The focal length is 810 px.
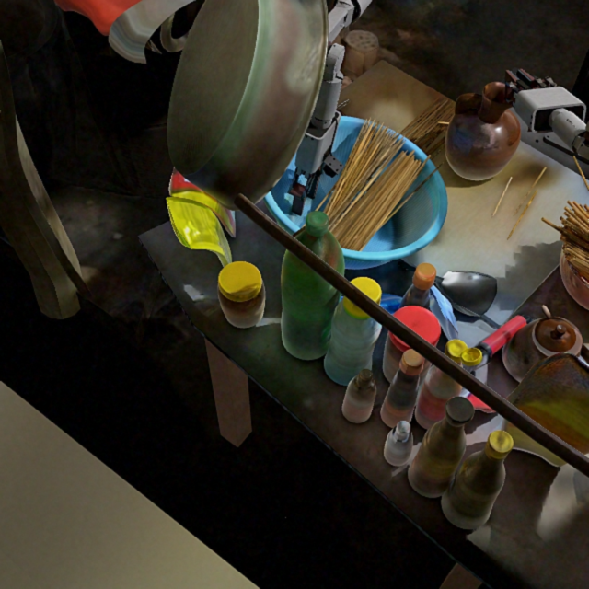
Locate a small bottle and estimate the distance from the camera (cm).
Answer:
[398, 451], 123.7 cm

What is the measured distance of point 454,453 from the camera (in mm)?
1131

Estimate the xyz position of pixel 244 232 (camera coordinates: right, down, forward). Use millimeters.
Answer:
(-96, -119, 1541)

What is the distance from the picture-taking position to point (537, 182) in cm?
160.2

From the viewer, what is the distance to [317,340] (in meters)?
1.33

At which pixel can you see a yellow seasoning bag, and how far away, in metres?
[205, 233], 1.409 metres

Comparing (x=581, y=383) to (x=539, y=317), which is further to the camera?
(x=539, y=317)

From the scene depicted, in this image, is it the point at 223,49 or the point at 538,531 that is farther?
the point at 538,531

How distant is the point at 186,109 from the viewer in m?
1.15

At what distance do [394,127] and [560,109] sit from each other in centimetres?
46.4

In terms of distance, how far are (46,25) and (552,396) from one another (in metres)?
1.60

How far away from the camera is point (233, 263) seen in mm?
1360

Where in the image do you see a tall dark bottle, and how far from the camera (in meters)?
[467,507], 1.182 meters

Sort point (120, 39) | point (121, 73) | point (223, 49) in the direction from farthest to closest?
point (121, 73) > point (120, 39) > point (223, 49)

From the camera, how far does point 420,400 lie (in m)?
1.28

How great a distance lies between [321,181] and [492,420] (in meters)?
0.56

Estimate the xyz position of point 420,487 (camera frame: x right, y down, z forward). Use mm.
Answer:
(195, 299, 1252)

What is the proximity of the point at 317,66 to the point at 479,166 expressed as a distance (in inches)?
24.32

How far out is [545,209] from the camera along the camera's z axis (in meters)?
1.57

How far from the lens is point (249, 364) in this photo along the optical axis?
1389 millimetres
